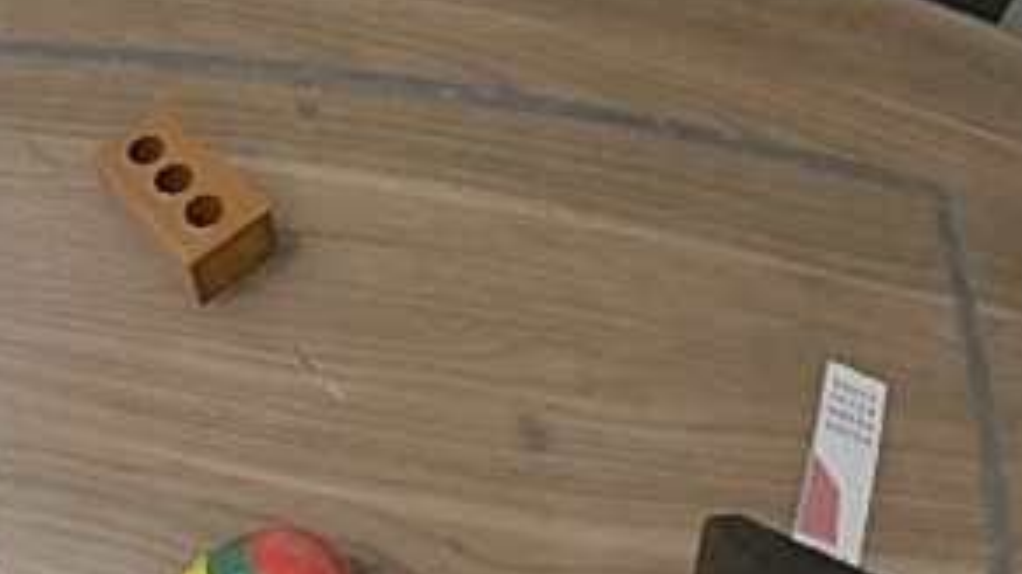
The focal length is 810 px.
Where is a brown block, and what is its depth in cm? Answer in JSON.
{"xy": [211, 257], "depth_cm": 37.5}
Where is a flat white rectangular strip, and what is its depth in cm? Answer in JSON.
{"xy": [834, 460], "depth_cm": 35.9}
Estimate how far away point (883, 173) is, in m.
0.47
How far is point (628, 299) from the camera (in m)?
0.41
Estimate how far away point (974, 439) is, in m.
0.37
